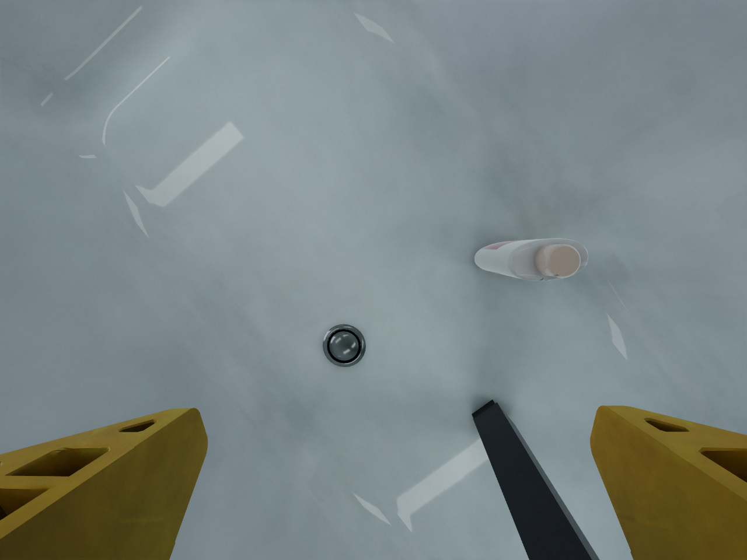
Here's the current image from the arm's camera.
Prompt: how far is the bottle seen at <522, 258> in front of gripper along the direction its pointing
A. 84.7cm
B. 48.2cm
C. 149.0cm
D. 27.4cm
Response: D. 27.4cm

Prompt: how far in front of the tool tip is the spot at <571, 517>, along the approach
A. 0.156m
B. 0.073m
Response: A. 0.156m

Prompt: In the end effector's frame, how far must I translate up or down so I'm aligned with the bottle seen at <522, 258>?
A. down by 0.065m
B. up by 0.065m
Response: A. down by 0.065m

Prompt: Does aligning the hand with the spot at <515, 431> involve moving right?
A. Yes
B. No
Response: A. Yes

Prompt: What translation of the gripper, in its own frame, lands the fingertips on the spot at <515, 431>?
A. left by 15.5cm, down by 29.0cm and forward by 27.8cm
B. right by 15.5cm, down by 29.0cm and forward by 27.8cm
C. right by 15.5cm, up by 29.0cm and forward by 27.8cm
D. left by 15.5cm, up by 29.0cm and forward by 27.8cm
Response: B. right by 15.5cm, down by 29.0cm and forward by 27.8cm

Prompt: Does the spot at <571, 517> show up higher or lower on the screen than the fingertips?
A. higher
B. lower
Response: B. lower

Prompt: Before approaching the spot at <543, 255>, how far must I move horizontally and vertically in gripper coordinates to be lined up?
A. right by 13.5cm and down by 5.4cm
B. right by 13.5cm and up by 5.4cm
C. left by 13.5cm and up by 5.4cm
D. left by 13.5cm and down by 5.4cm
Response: A. right by 13.5cm and down by 5.4cm

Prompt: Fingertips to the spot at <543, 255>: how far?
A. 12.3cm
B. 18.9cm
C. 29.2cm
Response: C. 29.2cm

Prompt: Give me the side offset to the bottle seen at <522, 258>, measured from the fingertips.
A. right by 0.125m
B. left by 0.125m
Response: A. right by 0.125m

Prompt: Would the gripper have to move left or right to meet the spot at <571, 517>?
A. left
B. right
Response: B. right

